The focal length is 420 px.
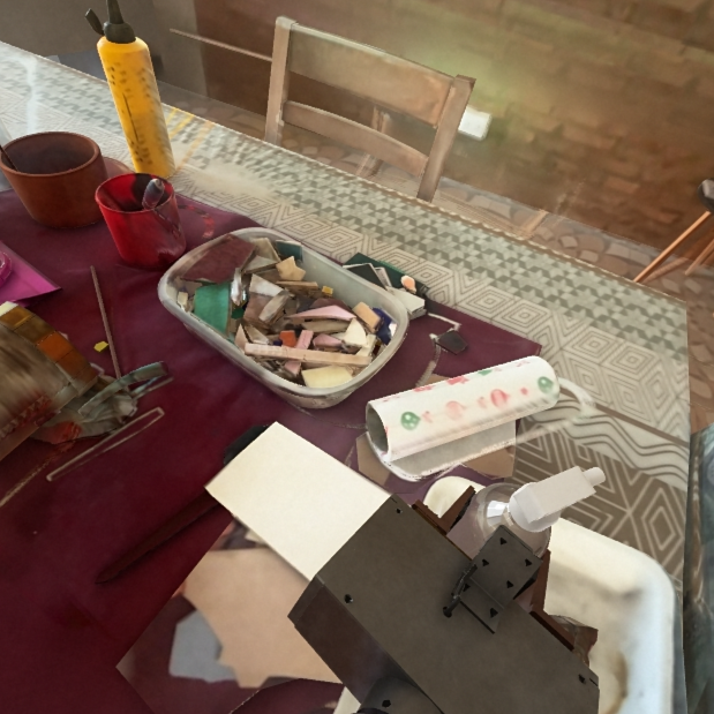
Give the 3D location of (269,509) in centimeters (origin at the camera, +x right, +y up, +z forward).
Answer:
(-7.7, -13.5, 36.8)

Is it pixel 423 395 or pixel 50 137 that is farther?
pixel 50 137

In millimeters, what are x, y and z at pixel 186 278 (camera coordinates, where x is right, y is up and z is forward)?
(-214, 98, 522)

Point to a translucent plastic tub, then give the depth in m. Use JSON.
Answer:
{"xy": [346, 284], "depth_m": 0.554}

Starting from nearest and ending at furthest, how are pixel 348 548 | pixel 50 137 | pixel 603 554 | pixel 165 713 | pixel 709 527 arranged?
pixel 348 548
pixel 165 713
pixel 603 554
pixel 709 527
pixel 50 137

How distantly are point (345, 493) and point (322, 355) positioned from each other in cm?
16.0

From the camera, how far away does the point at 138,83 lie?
0.609m

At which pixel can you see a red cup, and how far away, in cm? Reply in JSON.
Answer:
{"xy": [132, 232], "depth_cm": 54.2}

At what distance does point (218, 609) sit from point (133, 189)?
547mm

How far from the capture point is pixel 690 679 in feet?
1.325

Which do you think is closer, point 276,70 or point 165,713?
point 165,713

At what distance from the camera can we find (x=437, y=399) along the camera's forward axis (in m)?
0.433

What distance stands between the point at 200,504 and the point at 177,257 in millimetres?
369

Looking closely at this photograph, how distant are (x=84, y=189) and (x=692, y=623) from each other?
2.993 feet

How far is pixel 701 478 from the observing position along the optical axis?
0.503m

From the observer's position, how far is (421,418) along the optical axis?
42.0 cm

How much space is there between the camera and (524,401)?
0.460 meters

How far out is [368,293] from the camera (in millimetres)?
543

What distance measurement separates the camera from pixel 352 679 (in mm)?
204
